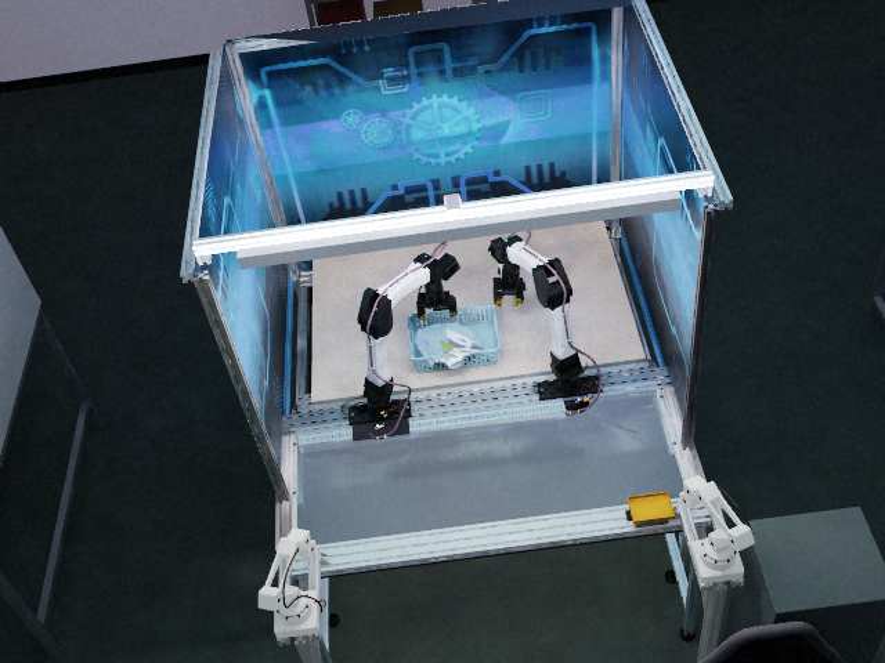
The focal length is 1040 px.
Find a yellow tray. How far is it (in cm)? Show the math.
Pixel: (658, 503)
Opposite edges: (630, 510), (671, 505)
Span in the image = sqrt((671 - 630)**2 + (510 - 505)**2) = 41 px
Real span ~ 11.7 cm
Depth = focal length * real span / span in the image = 1040 * 11.7 / 41 = 296.8 cm
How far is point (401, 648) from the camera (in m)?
3.59
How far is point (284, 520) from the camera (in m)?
3.10
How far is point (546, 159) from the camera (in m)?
3.66
